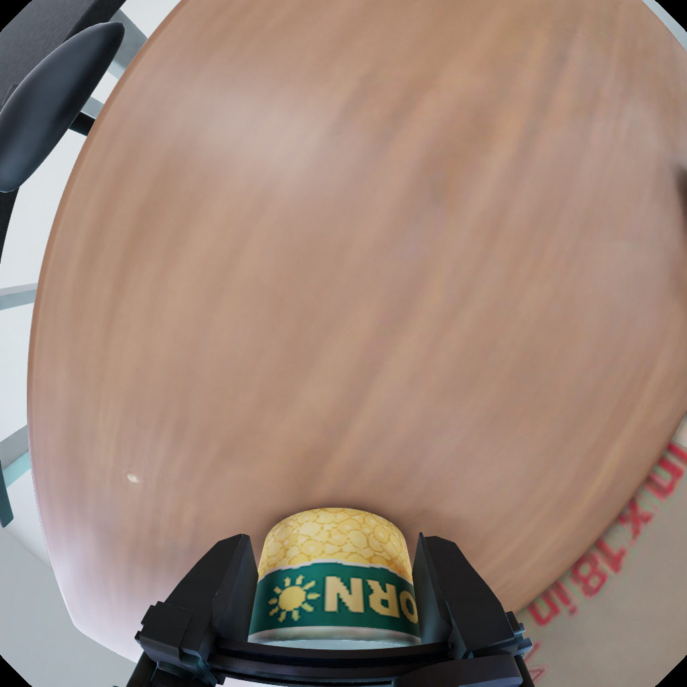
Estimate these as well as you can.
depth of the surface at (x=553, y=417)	11 cm.
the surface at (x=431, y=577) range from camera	7 cm.
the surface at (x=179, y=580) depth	13 cm.
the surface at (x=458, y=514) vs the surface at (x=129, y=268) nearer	The surface at (x=129, y=268).
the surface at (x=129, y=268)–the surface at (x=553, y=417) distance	17 cm.
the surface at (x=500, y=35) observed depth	7 cm.
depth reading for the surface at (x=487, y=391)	11 cm.
